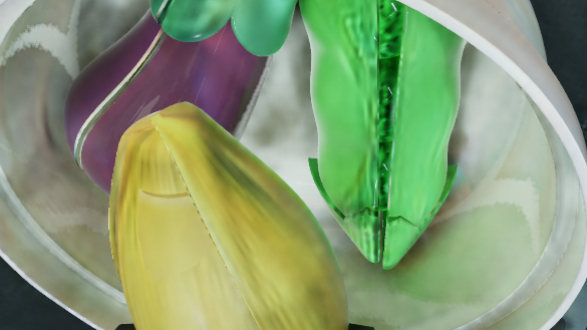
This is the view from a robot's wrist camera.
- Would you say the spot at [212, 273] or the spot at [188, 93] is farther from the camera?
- That would be the spot at [188, 93].
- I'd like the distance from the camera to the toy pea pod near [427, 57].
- 120 mm, roughly.
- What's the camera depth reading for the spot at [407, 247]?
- Approximately 161 mm.
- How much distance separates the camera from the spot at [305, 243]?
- Approximately 89 mm.
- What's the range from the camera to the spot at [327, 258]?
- Depth: 94 mm.
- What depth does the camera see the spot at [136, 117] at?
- 134 mm from the camera.
